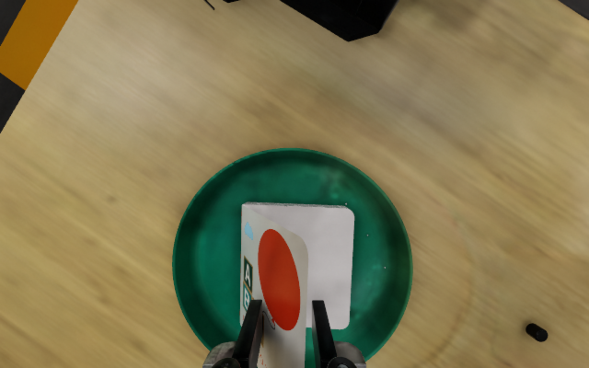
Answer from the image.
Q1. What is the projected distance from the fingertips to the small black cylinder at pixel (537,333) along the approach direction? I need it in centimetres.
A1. around 3.3 cm

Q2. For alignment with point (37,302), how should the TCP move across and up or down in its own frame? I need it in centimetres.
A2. left: 24.1 cm and down: 3.6 cm

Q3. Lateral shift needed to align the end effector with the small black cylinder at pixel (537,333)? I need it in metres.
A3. right: 0.199 m

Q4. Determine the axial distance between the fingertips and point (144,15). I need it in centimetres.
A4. around 5.9 cm

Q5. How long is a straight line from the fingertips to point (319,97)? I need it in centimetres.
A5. around 16.2 cm

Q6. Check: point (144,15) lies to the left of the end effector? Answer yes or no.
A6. yes

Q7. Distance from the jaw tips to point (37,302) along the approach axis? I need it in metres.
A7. around 0.061 m

